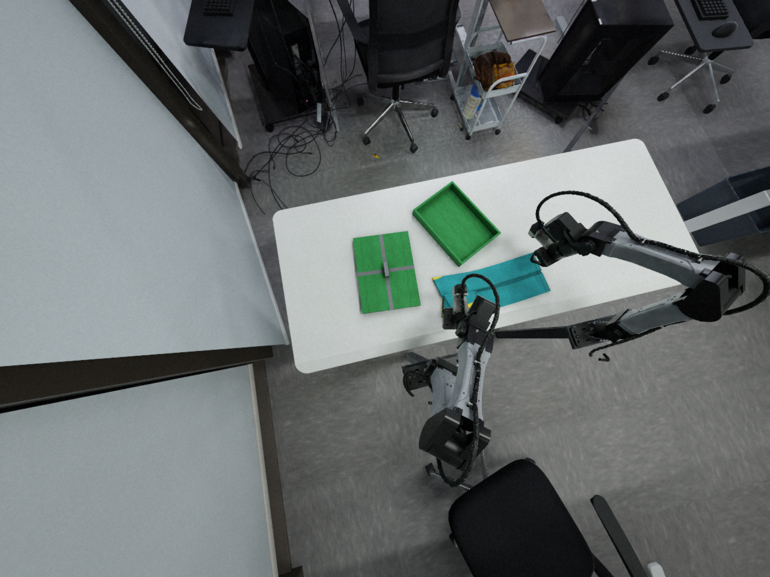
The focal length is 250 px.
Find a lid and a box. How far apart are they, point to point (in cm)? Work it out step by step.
Lid: pixel (393, 280), depth ≈ 93.2 cm
Box: pixel (441, 208), depth ≈ 101.0 cm
Gap across the image ≈ 35.7 cm
Depth gap = 101.0 - 93.2 = 7.8 cm
Distance = sqrt(gap across the image^2 + depth gap^2) = sqrt(35.7^2 + 7.8^2) = 36.5 cm
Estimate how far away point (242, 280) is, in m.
1.329
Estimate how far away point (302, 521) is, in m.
1.451
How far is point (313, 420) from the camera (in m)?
1.559
